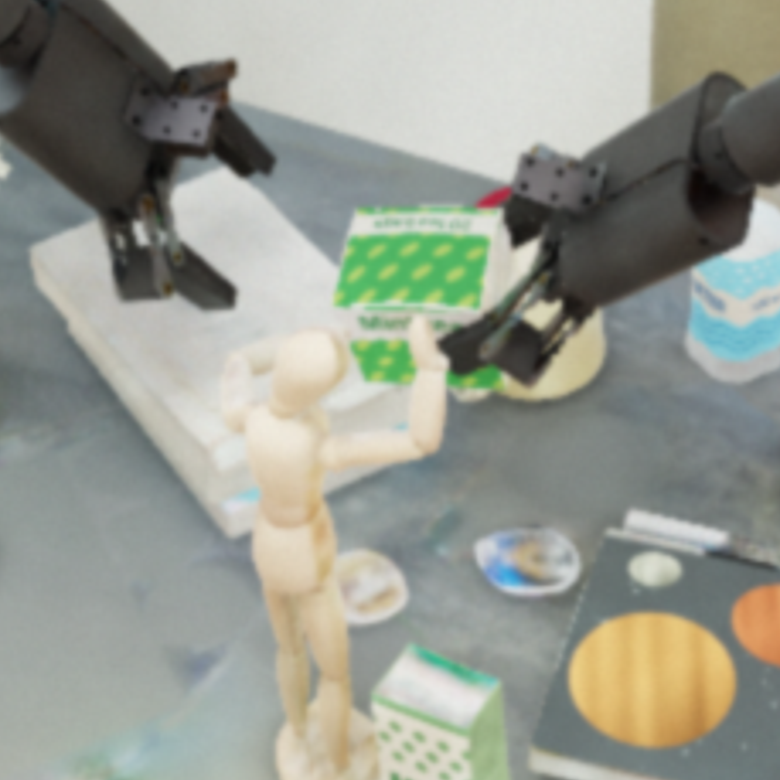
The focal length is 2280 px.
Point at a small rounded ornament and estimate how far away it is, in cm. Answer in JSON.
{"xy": [553, 567], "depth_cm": 132.6}
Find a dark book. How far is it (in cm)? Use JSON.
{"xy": [706, 730], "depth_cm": 117.4}
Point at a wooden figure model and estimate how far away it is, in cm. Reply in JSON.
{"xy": [301, 441], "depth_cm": 102.3}
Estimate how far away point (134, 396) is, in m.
1.408
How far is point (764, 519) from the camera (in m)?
1.351
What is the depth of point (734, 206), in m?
1.093
